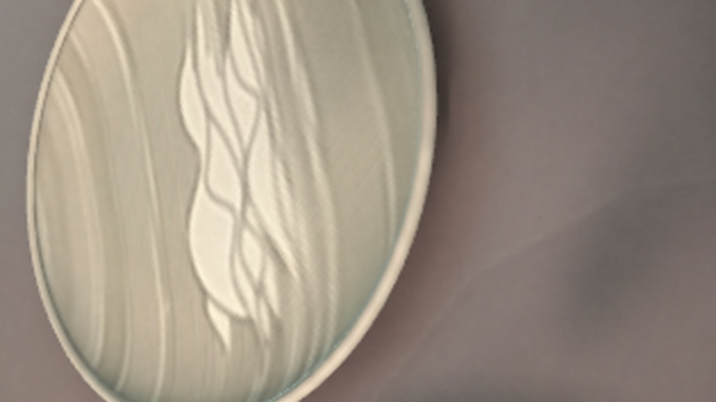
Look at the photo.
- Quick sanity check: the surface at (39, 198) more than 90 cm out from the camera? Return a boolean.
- False
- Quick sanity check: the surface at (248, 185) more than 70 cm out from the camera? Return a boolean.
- False
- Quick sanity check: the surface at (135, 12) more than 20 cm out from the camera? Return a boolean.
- True
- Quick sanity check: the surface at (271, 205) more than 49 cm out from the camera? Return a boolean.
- False
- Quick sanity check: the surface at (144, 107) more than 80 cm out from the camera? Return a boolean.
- False
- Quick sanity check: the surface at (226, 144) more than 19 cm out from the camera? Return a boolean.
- True
